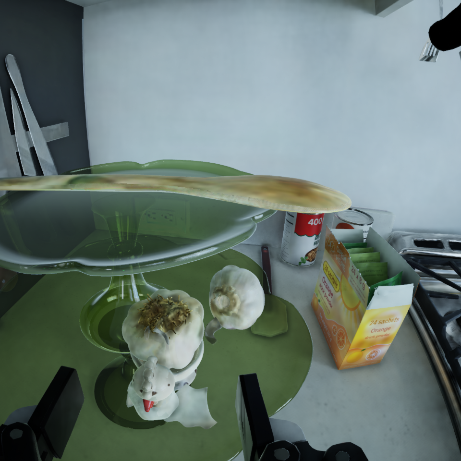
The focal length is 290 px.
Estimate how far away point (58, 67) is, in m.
0.455
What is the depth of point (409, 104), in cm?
42.0
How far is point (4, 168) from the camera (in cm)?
37.0
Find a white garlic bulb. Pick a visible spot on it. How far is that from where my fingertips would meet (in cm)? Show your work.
Where the fingertips would meet: at (158, 377), depth ≈ 12.0 cm
White garlic bulb: at (170, 312), depth ≈ 16.1 cm
Ahead = object depth - fingertip depth = 16.1 - 12.0 = 4.1 cm
Right of the fingertips ≈ 0.3 cm
Down from the fingertips ≈ -2.0 cm
Distance = √(ahead² + right² + down²) = √(4.1² + 0.3² + (-2.0)²) = 4.6 cm
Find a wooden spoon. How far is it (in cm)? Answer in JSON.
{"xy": [238, 192], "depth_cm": 16.0}
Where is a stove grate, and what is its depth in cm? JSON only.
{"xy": [424, 301], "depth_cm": 34.5}
